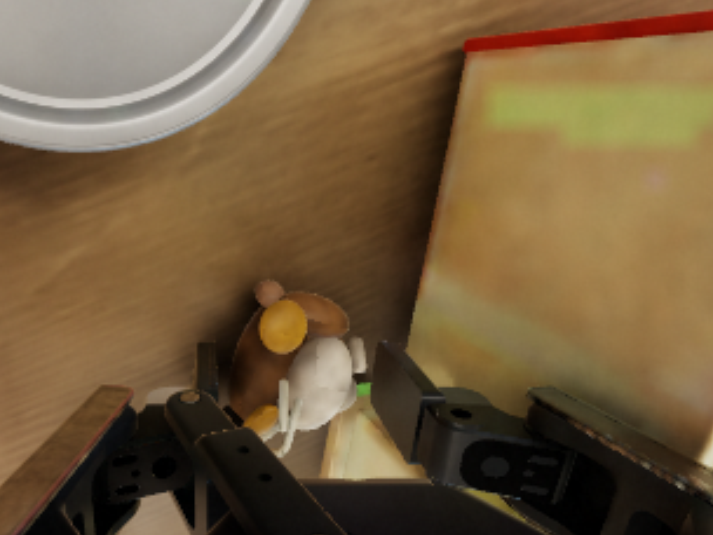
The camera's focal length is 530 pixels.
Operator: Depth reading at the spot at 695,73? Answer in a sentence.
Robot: The range from the camera to the spot at 695,73 is 12.3 cm.
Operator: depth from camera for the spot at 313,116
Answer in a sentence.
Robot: The depth at the spot at 313,116 is 15.5 cm.
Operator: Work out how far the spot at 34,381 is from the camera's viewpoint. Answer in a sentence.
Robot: The spot at 34,381 sits 13.2 cm from the camera.
